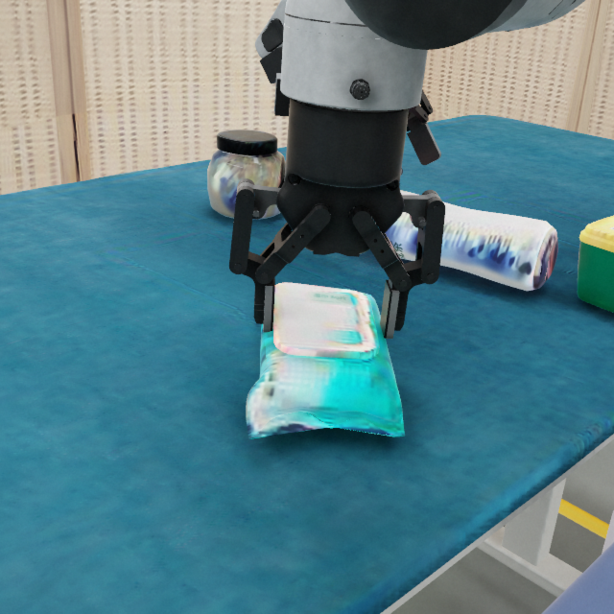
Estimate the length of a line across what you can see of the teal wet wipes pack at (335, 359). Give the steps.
True span ≈ 8.6 cm
Opposite edges: (260, 361), (390, 358)
Apparent span = √((390 − 260)² + (361 − 358)²) = 130 px
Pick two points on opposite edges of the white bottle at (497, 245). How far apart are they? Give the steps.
True span ≈ 6.2 cm
Opposite edges: (491, 280), (503, 214)
Apparent span = √((503 − 491)² + (280 − 214)²) = 67 px
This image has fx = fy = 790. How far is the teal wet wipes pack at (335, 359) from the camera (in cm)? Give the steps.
Distance = focal length × true span ÷ apparent span = 790 × 8.6 ÷ 130 = 52.3 cm
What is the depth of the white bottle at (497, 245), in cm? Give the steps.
Distance = focal length × true span ÷ apparent span = 790 × 6.2 ÷ 67 = 73.1 cm
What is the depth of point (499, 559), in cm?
157.4
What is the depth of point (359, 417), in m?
0.482
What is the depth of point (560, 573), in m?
1.514
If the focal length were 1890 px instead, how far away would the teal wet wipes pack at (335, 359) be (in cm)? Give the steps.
Distance = focal length × true span ÷ apparent span = 1890 × 8.6 ÷ 130 = 125.0 cm
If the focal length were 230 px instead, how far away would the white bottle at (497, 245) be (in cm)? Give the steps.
Distance = focal length × true span ÷ apparent span = 230 × 6.2 ÷ 67 = 21.3 cm
